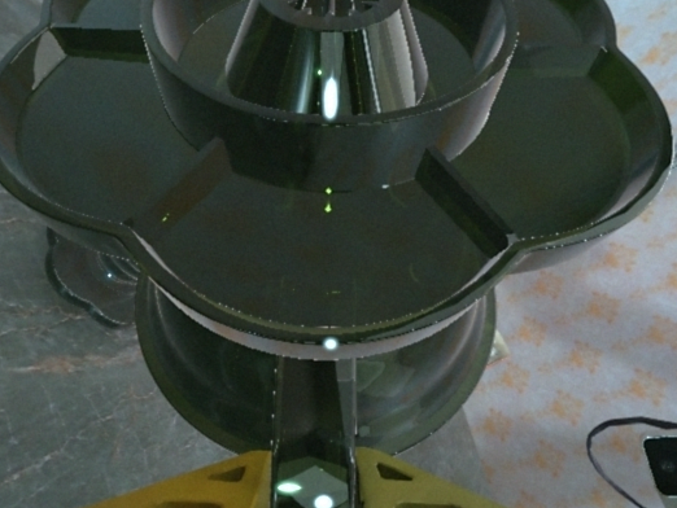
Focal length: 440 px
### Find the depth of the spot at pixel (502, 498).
786 millimetres

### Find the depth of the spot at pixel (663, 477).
326 millimetres

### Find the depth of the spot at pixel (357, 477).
72 millimetres

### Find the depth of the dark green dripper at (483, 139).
65 millimetres

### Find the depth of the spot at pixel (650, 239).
792 millimetres

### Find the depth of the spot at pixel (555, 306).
839 millimetres

